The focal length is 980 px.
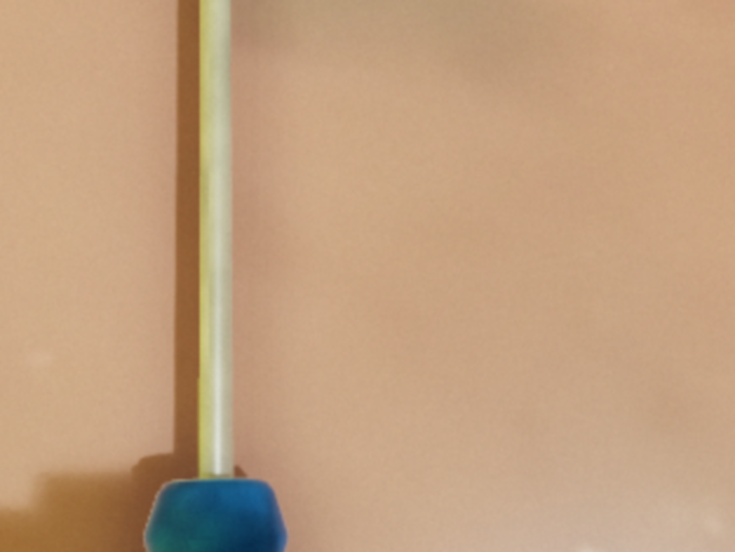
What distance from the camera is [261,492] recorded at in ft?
0.34

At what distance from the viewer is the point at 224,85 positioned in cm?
11.6

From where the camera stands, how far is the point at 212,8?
0.12 meters

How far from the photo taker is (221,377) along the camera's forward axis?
109 millimetres

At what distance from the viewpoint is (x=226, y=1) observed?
0.12 m

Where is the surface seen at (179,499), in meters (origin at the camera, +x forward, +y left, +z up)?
(0.102, 0.020, -0.023)

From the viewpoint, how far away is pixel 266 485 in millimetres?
106

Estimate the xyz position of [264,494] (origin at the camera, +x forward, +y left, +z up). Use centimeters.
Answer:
(10.4, 1.1, -2.3)

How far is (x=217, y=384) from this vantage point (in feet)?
0.35

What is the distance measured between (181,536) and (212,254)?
1.23 inches

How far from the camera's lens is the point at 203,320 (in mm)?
110

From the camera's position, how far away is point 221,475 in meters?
0.11

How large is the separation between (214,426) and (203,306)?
14 mm

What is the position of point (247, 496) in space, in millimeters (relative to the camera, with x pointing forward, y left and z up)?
(102, 13, -23)
